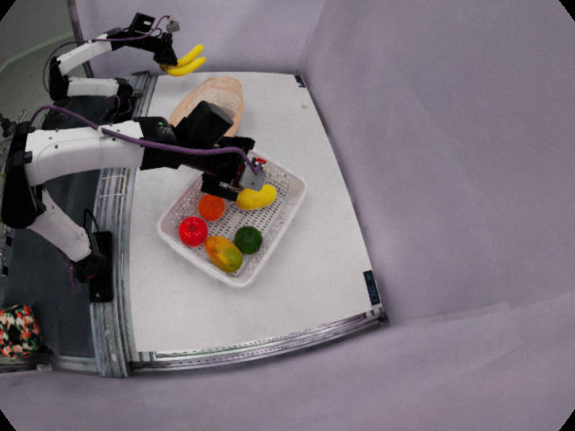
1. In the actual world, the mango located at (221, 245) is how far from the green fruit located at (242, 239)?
5.3 centimeters
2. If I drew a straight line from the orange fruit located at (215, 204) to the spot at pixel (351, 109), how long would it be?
55.7 centimeters
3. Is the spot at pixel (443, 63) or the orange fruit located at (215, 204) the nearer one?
The spot at pixel (443, 63)
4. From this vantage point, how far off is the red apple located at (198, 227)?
55.2 centimeters
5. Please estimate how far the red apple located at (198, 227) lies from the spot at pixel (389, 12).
80.4 centimeters
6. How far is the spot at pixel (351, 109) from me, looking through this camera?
75.8 centimeters
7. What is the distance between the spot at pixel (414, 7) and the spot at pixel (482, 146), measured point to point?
40.4 centimeters
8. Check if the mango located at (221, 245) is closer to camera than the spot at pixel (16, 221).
Nope
